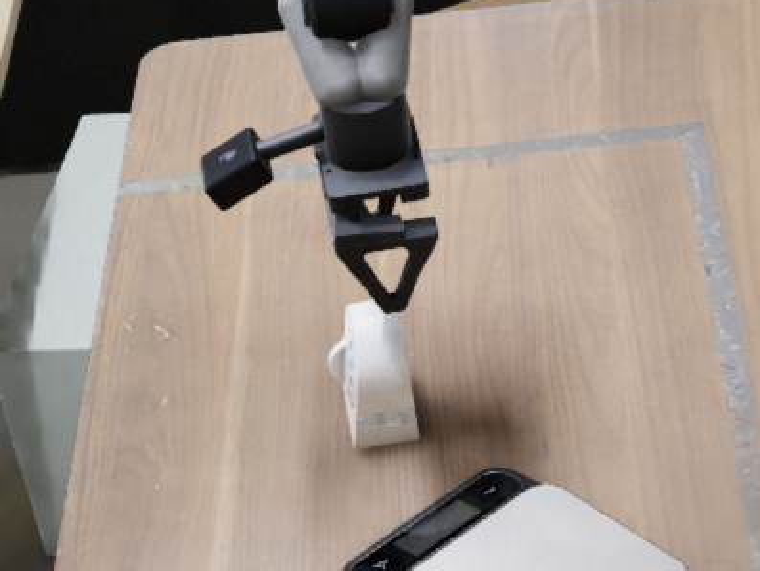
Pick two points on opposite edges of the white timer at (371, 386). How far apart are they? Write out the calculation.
Real size ≈ 9.9 cm
Opposite edges: (357, 302), (382, 444)
Size in pixels = √((382 - 357)² + (444 - 302)²) = 144 px
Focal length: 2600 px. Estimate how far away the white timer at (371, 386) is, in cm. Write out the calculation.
Distance from the camera = focal length × real size / size in pixels = 2600 × 9.9 / 144 = 178.8 cm
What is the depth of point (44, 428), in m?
2.92
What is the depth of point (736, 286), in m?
1.88
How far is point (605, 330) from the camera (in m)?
1.86
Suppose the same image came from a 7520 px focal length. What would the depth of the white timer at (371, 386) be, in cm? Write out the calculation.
Distance from the camera = focal length × real size / size in pixels = 7520 × 9.9 / 144 = 517.0 cm
